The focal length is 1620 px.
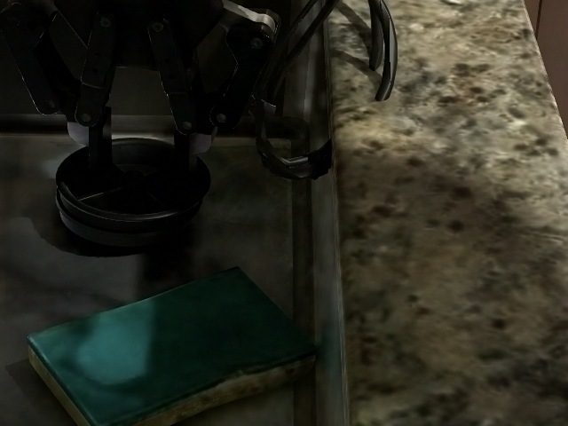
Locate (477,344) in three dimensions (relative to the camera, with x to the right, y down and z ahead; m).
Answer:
(0.062, 0.043, 0.523)

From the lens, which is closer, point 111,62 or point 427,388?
point 427,388

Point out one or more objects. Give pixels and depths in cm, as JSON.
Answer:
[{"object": "green sponge", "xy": [197, 326], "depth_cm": 75.5}]

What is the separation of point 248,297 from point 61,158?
0.182 meters

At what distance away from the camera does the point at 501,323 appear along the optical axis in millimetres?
533

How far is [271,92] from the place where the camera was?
0.643 m

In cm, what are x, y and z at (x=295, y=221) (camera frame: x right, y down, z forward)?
(0.6, 0.4, 85.6)

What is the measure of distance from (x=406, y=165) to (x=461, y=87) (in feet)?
0.229

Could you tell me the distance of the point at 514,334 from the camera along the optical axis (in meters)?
0.528

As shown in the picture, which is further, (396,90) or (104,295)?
(104,295)

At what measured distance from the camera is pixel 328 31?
2.343ft

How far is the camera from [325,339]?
2.236ft

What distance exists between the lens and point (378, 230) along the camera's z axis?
0.578 meters

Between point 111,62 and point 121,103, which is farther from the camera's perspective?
point 121,103

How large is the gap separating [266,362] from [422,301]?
0.204 metres

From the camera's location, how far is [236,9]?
2.575 feet

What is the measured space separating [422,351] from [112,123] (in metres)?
0.445

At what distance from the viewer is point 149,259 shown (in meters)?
0.829
